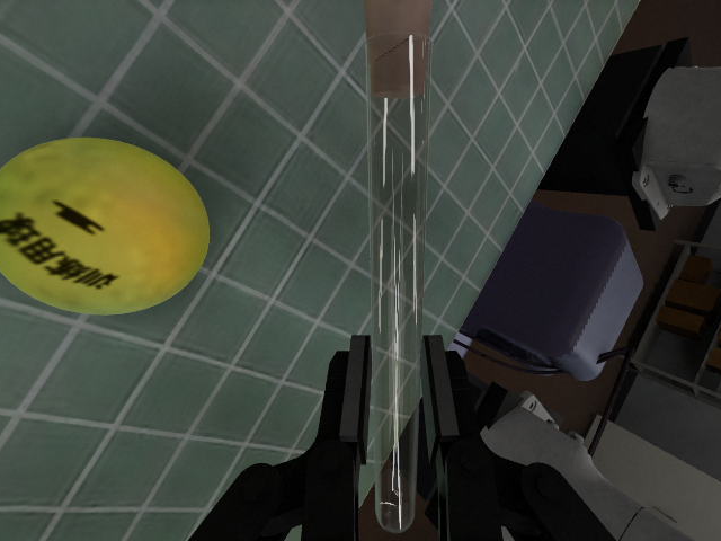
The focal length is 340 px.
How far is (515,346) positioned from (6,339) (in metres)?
0.545

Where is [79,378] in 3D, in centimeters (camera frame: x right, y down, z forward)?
(-13.6, 5.3, 17.8)

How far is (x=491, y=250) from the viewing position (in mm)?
323

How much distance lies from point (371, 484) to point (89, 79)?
34.8 cm

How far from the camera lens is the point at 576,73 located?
32.3cm

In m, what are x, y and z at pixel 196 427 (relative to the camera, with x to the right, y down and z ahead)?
(-0.099, 0.096, 0.215)

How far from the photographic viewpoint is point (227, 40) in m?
0.172

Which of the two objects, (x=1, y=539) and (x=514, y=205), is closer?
(x=1, y=539)

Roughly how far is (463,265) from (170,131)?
9.44 inches

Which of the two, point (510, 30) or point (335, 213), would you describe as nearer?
point (335, 213)

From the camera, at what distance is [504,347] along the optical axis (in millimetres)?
523

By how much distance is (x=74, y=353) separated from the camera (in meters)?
0.174

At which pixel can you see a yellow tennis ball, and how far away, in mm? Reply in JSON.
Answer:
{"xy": [37, 220], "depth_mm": 108}

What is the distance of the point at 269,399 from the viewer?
0.776 feet

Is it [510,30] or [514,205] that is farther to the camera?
[514,205]

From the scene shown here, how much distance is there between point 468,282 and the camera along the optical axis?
12.45 inches

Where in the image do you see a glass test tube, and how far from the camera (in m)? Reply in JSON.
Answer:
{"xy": [399, 106], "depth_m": 0.092}

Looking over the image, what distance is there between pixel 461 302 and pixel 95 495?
28.5 cm

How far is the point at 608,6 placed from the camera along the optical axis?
1.061 feet
